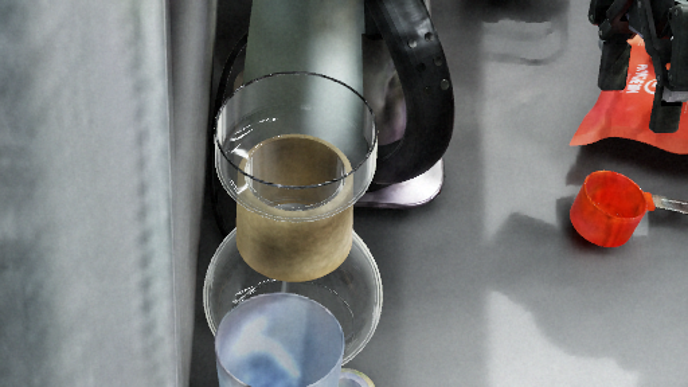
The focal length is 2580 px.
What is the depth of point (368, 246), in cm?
198.8
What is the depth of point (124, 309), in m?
1.63
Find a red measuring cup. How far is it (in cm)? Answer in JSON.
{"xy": [612, 208], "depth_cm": 201.5}
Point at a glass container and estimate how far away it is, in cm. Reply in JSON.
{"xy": [308, 172], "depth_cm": 185.4}
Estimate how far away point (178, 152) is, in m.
1.65
